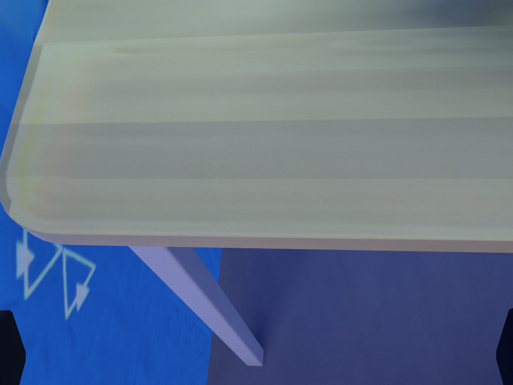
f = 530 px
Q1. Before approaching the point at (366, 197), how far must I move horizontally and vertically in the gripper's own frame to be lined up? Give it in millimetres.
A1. 57 millimetres right, 67 millimetres down

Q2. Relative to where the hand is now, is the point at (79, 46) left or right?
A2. left

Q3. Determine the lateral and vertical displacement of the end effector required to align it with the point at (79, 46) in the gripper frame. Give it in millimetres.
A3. 120 millimetres left, 20 millimetres down

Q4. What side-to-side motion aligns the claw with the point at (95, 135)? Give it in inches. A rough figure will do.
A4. 4 inches left

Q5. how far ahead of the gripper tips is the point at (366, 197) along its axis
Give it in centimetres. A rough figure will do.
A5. 16 centimetres

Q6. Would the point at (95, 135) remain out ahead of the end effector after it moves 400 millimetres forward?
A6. no

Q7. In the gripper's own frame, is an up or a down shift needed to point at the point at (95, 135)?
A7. down

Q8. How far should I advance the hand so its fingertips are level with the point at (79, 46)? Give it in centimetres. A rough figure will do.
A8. 28 centimetres

